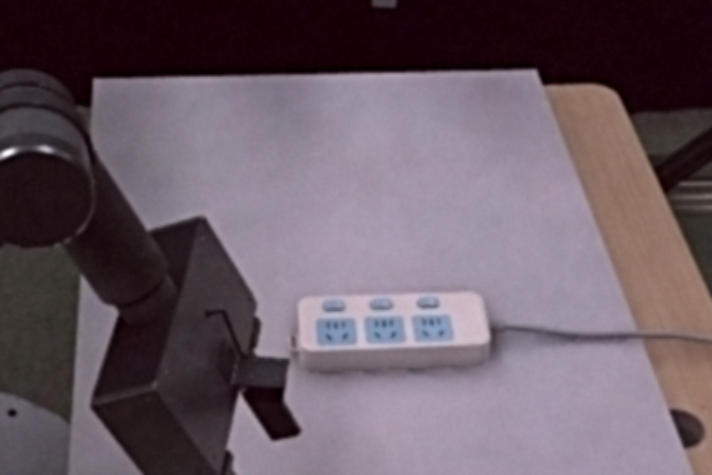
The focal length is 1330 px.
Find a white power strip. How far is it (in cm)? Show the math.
Location: (456, 321)
Edge pixels: (289, 335), (507, 326)
Size in pixels = √((507 - 289)² + (335 - 326)²) = 218 px
Physical size ≈ 19.1 cm
Depth = focal length × physical size / size in pixels = 1330 × 19.1 / 218 = 116.5 cm
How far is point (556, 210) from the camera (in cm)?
134.0
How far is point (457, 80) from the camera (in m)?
1.500
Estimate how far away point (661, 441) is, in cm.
111.8
